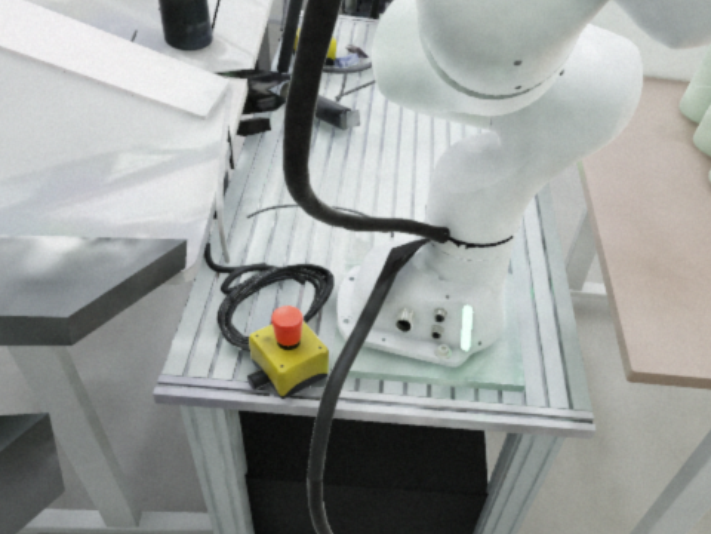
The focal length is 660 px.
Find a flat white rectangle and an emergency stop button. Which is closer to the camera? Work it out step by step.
Flat white rectangle: pixel (76, 52), depth ≈ 106.6 cm
Emergency stop button: pixel (288, 347), depth ≈ 76.6 cm
Depths: 76.6 < 106.6
Closer to the camera: emergency stop button
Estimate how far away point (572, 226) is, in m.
2.322
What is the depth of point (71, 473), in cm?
152.0
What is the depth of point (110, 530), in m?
1.376
